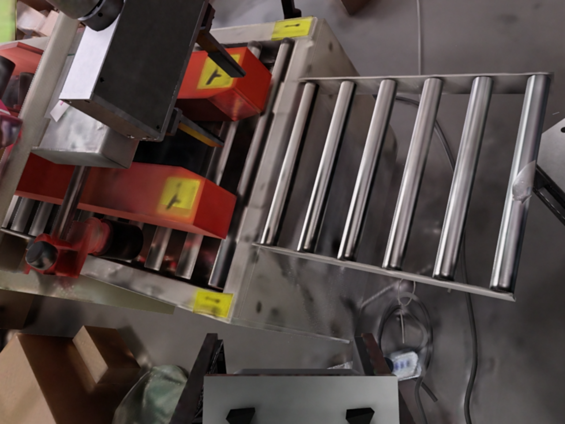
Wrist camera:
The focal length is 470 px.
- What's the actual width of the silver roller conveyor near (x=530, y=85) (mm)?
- Looks like 353 mm.
